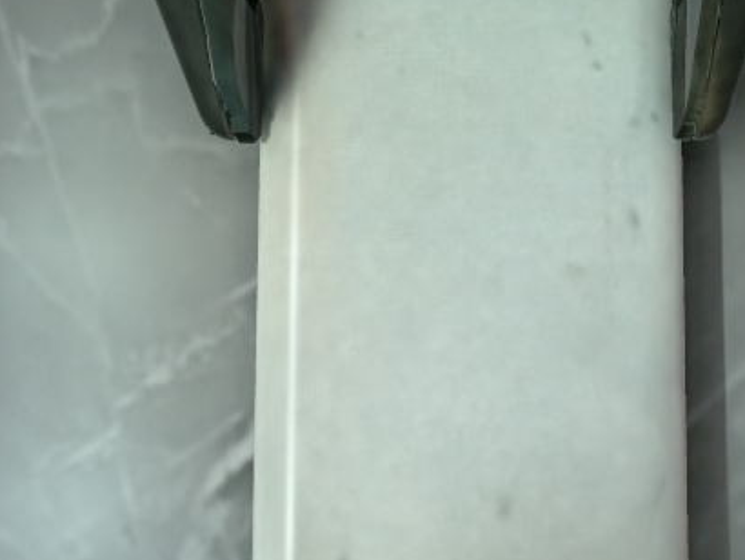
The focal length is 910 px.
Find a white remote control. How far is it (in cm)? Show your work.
Pixel: (391, 444)
Edge pixels: (256, 381), (685, 381)
Size in pixels = 685 - 256 = 429 px
Real size: about 5.1 cm
Depth = focal length * real size / size in pixels = 910 * 5.1 / 429 = 10.8 cm
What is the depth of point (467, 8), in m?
0.110
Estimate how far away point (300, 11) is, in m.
0.111
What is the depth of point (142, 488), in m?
0.125
